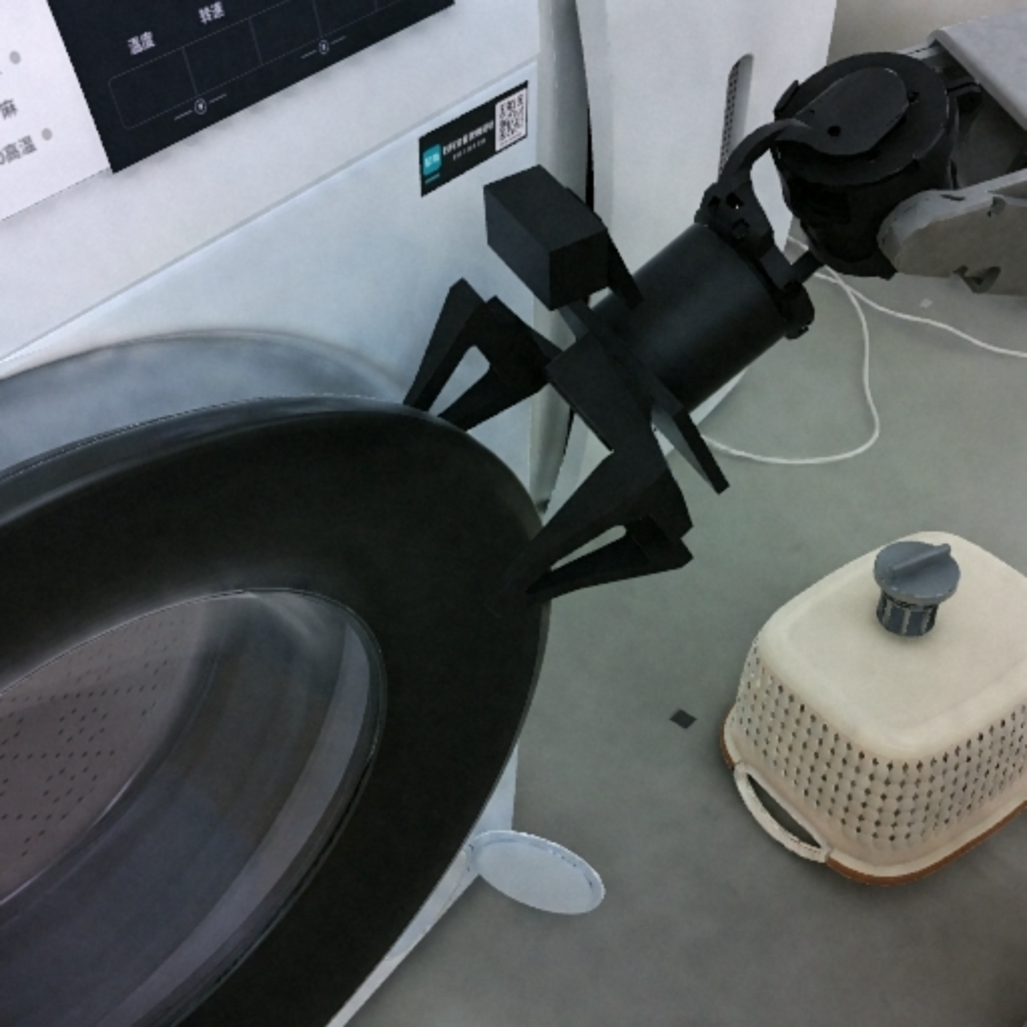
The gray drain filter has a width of 57 millimetres.
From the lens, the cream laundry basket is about 941 millimetres away.
